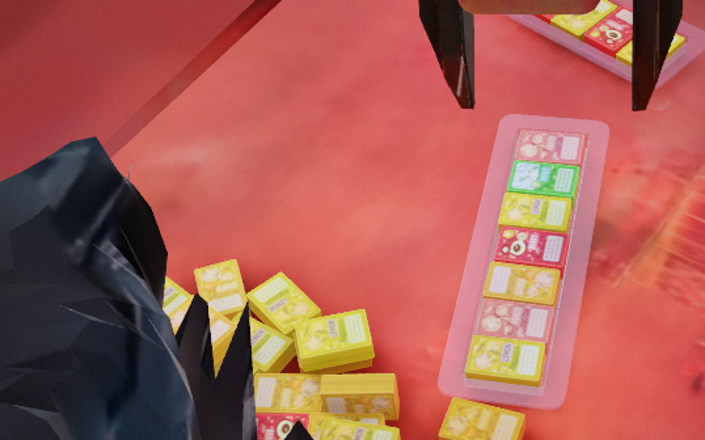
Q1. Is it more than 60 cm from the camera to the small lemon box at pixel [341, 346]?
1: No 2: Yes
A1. 1

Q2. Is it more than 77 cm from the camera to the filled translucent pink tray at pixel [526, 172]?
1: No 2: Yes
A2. 1

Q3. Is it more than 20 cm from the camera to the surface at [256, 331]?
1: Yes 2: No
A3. 1

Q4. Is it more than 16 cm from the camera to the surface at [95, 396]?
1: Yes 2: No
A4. 1

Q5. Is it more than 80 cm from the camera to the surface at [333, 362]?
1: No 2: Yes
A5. 1

